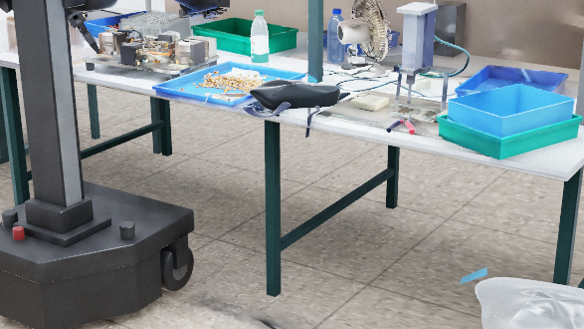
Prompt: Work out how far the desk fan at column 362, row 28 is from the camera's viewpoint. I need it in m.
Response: 3.2 metres

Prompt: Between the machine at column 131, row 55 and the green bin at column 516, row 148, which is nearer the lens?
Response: the green bin

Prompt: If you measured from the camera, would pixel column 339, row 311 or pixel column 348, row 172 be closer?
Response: pixel column 339, row 311

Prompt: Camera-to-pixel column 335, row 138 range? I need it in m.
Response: 4.8 metres

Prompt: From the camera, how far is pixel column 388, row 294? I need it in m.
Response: 3.2 metres

